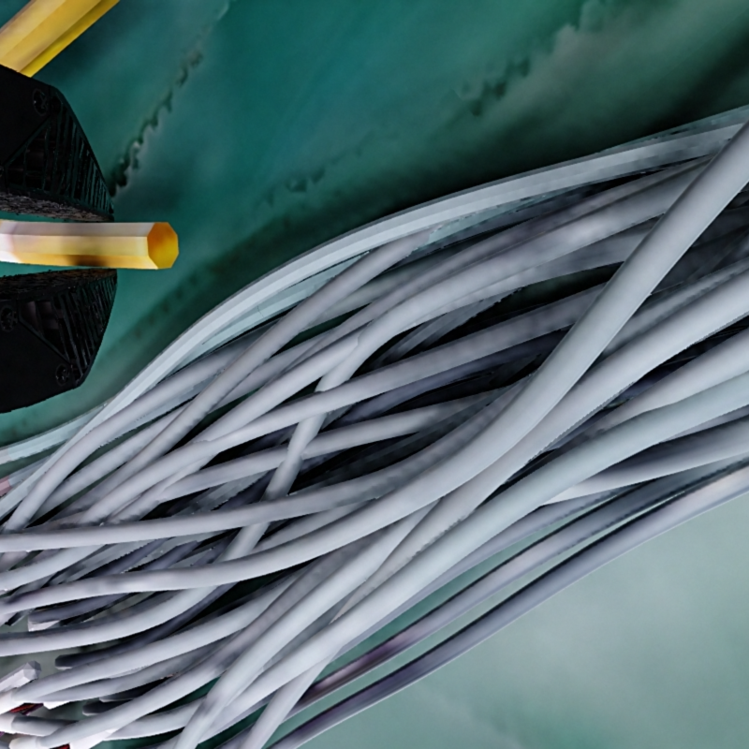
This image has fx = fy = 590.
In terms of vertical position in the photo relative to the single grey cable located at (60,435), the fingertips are further up.
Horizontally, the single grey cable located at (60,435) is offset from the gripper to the left.
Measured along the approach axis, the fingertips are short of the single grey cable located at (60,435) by 2 centimeters.
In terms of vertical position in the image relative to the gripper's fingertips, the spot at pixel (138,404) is further down.
